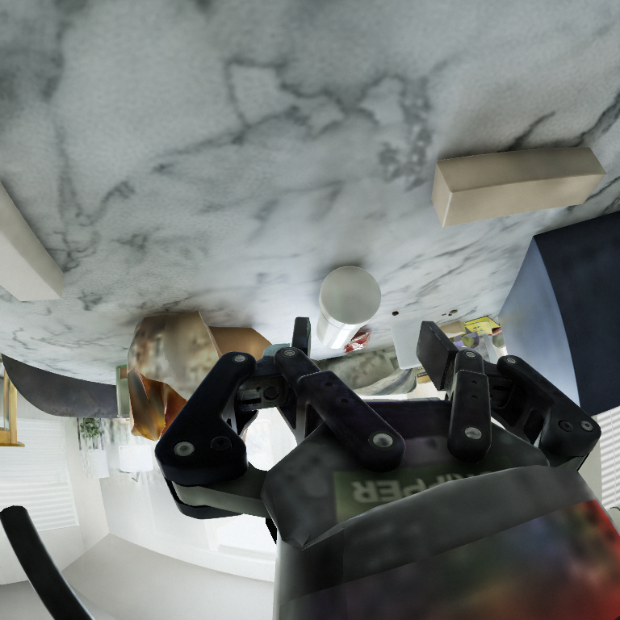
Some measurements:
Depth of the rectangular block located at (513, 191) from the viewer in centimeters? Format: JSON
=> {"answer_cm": 9.2}
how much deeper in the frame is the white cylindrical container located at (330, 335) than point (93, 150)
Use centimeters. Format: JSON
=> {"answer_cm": 13.9}
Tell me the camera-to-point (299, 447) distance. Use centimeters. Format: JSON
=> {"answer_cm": 7.8}
